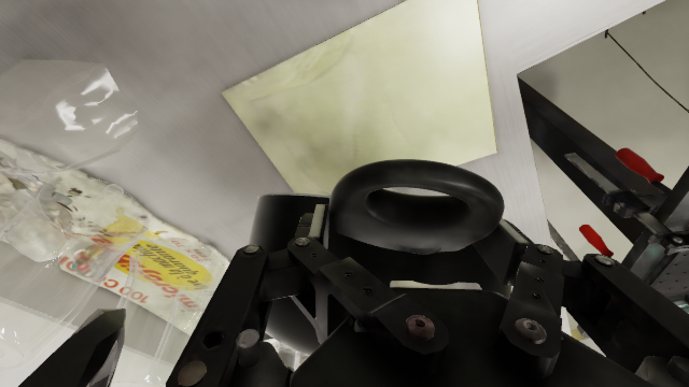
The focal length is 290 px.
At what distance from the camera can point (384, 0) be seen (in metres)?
0.276

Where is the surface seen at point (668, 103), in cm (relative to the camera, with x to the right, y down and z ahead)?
(142.1, -39.5, 128.2)

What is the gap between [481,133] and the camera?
14.34 inches

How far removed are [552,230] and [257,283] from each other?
32.21 inches

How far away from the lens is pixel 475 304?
0.284 feet

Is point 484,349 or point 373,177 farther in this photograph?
point 373,177

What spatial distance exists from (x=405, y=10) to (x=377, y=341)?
0.301 m

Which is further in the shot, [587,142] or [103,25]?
[587,142]

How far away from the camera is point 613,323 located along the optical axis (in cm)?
9.5

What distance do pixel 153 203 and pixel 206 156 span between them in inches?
5.52

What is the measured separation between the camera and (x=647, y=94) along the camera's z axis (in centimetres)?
125.5

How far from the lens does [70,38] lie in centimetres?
30.0

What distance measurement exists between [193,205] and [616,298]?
1.587 ft

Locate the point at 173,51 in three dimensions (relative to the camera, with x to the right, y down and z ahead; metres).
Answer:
(-0.180, -0.150, 0.307)

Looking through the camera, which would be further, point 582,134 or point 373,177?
point 582,134

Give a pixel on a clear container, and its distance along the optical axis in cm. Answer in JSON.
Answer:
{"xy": [67, 210], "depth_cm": 36.7}

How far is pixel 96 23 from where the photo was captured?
29.1 centimetres

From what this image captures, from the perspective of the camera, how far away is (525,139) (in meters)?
0.371
